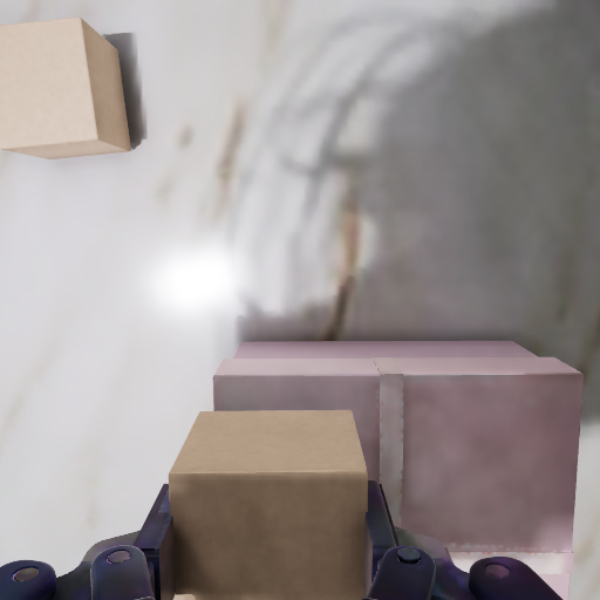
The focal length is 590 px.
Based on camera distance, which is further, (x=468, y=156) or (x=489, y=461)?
(x=468, y=156)

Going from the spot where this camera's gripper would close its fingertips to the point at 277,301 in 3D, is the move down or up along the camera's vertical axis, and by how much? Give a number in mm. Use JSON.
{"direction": "up", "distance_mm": 63}

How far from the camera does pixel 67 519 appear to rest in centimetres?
32.0

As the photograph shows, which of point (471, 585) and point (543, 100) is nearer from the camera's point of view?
point (471, 585)

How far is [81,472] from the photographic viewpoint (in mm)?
316

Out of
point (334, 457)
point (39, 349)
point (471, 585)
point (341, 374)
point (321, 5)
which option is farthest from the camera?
point (39, 349)

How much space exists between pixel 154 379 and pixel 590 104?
0.848ft

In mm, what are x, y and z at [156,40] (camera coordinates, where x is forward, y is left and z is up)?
(283, 69, 125)

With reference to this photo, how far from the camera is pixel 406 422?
0.236m

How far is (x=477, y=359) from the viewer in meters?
0.256

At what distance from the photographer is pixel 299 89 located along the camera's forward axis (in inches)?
11.26

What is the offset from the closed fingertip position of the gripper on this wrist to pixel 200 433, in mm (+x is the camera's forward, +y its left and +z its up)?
(-1, 22, 23)

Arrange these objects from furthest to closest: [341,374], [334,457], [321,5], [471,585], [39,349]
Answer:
1. [39,349]
2. [321,5]
3. [341,374]
4. [334,457]
5. [471,585]

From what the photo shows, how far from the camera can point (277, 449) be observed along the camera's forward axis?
0.550ft

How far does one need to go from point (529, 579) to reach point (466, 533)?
12.8 cm

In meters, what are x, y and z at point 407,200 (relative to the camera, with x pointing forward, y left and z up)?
(0.294, -0.054, 0.050)

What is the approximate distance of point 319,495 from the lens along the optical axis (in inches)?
6.07

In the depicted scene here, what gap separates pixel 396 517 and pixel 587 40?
9.42 inches

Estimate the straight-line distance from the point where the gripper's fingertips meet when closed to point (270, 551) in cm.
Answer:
2.5

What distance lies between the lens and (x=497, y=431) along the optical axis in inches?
9.31

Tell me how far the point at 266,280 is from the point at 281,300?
0.042 ft

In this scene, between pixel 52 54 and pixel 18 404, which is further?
pixel 18 404

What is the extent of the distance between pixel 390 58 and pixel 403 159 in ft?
0.160

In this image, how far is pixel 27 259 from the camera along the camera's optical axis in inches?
11.76

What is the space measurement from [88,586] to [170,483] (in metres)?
0.031

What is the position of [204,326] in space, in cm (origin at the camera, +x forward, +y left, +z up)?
(30.4, 4.9, -1.4)

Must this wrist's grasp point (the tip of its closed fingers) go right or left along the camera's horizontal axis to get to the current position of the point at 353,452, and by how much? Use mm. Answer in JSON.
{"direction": "right", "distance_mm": 23}
